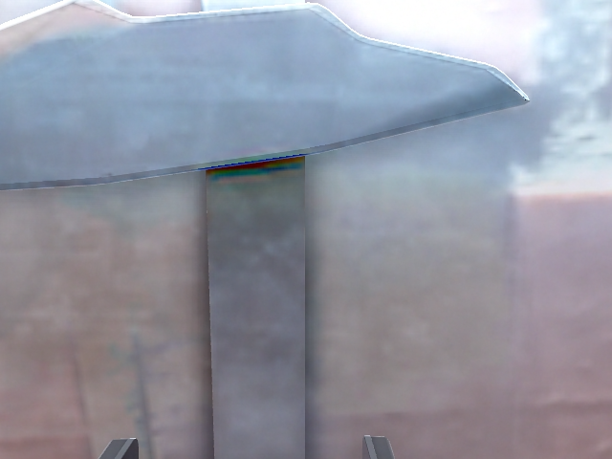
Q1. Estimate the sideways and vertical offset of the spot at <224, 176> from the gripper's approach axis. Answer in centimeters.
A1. 0.9 centimetres to the left, then 8.4 centimetres up

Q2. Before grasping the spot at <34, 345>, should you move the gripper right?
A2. Nope

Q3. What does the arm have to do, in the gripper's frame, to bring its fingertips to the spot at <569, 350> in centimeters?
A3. 10.9 centimetres to the right, then 2.3 centimetres up, then 3.1 centimetres forward

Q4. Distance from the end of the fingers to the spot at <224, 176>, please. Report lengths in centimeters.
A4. 8.5 centimetres

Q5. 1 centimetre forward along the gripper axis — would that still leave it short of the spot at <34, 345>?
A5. Yep

